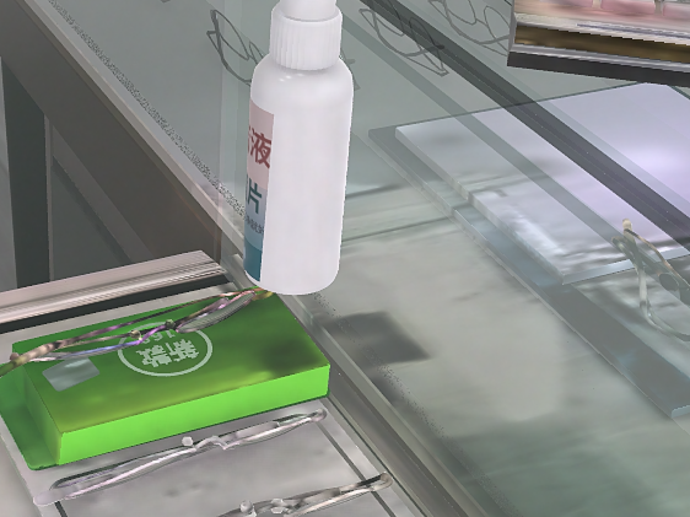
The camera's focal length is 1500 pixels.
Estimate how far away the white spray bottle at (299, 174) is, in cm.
47.4
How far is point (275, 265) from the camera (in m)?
0.470
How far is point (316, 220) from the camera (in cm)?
46.2
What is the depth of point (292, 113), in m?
0.442
